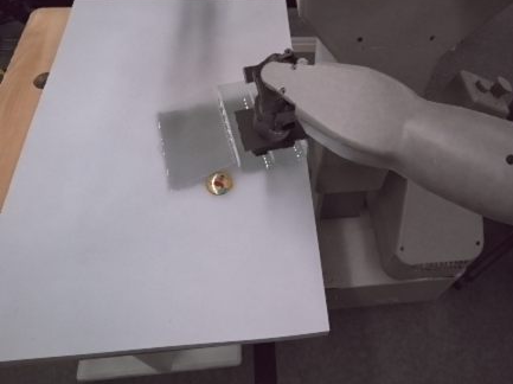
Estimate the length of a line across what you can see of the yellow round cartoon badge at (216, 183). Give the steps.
True span ≈ 4.3 cm
Edge pixels: (206, 183), (231, 183)
Apparent span = 231 - 206 = 25 px
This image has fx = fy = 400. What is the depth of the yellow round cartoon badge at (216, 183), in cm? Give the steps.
Depth = focal length * true span / apparent span = 400 * 4.3 / 25 = 68.8 cm
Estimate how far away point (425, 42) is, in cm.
57.2
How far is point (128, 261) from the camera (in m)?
0.603
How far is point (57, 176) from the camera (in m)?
0.677
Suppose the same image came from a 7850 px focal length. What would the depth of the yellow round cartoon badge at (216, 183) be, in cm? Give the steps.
Depth = focal length * true span / apparent span = 7850 * 4.3 / 25 = 1350.2 cm
